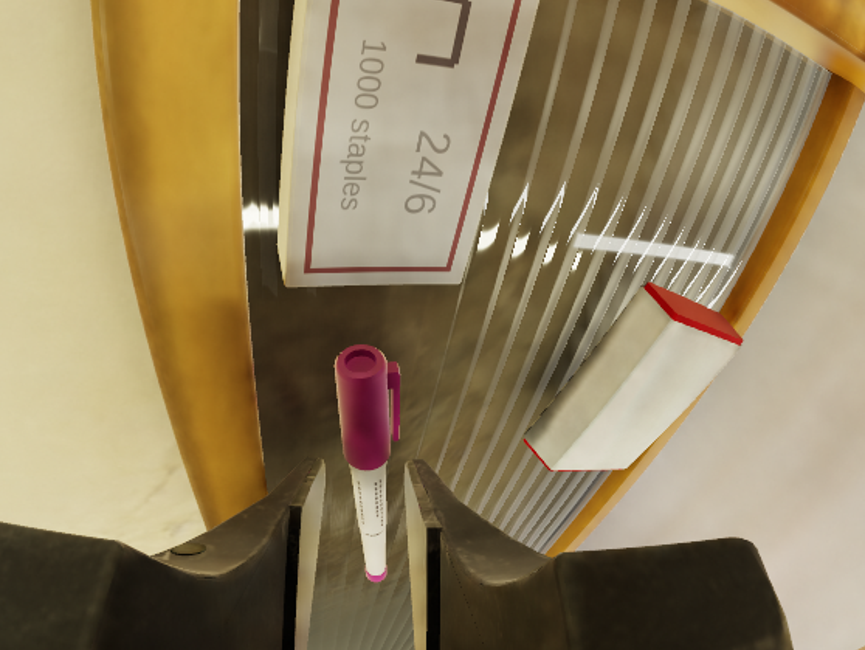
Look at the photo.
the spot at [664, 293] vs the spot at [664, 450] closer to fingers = spot at [664, 293]
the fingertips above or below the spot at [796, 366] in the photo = below
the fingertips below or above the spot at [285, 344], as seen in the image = below
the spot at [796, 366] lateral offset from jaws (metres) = right by 0.20
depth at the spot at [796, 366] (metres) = 0.19
